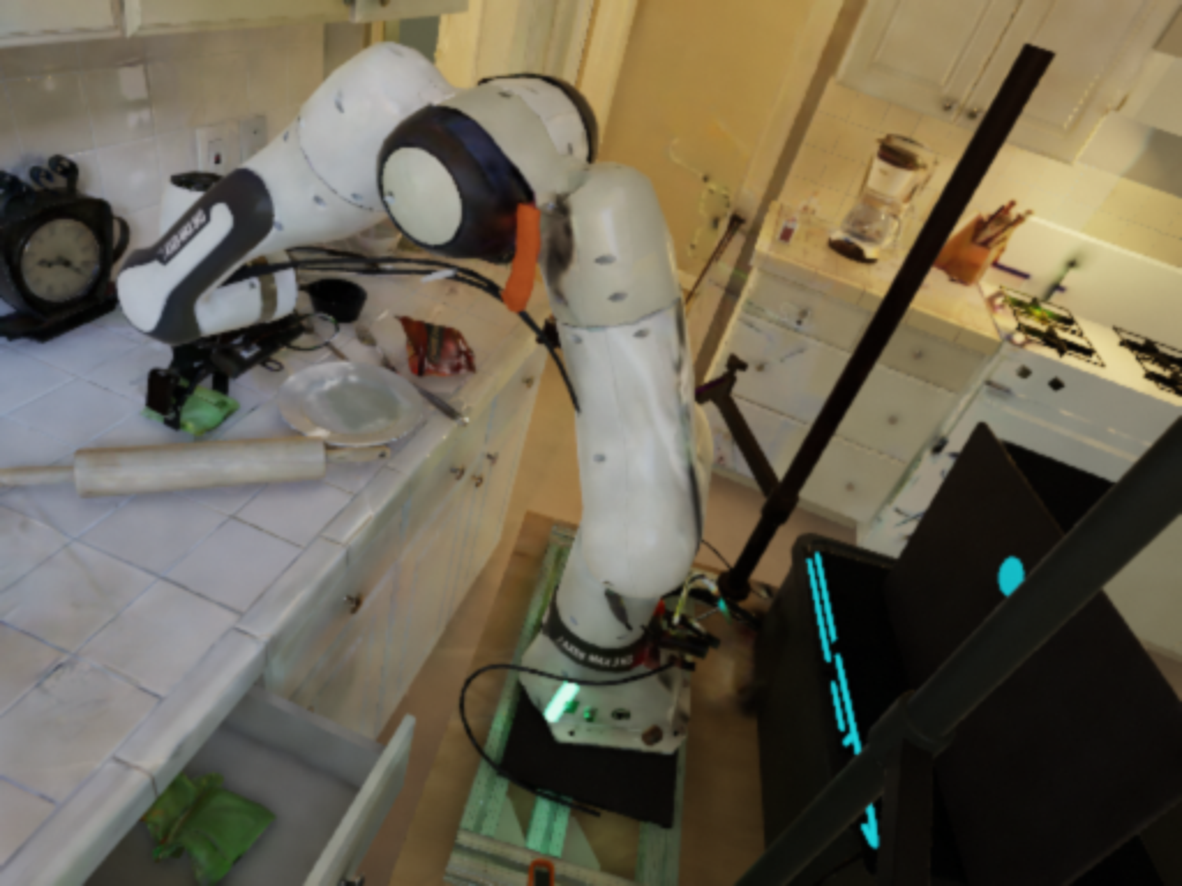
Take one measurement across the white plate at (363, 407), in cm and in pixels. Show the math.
Real size ≈ 20.8 cm
Opposite edges: (277, 404), (422, 404)
Size in pixels = 422 - 277 = 145 px
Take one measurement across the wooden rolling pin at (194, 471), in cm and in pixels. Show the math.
Real size ≈ 5.6 cm
Opposite edges: (193, 443), (196, 488)
Size in pixels = sqrt((196 - 193)^2 + (488 - 443)^2) = 45 px
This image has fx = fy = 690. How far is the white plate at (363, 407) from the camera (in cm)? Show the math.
Distance = focal length * real size / size in pixels = 690 * 20.8 / 145 = 99.0 cm
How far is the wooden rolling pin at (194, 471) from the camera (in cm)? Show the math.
Distance = focal length * real size / size in pixels = 690 * 5.6 / 45 = 85.9 cm
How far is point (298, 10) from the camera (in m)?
0.882
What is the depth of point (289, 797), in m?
0.804
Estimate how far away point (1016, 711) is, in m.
0.560
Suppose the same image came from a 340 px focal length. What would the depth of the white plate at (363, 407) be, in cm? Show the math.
Distance = focal length * real size / size in pixels = 340 * 20.8 / 145 = 48.8 cm
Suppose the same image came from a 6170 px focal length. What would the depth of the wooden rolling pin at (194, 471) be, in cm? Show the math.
Distance = focal length * real size / size in pixels = 6170 * 5.6 / 45 = 767.8 cm
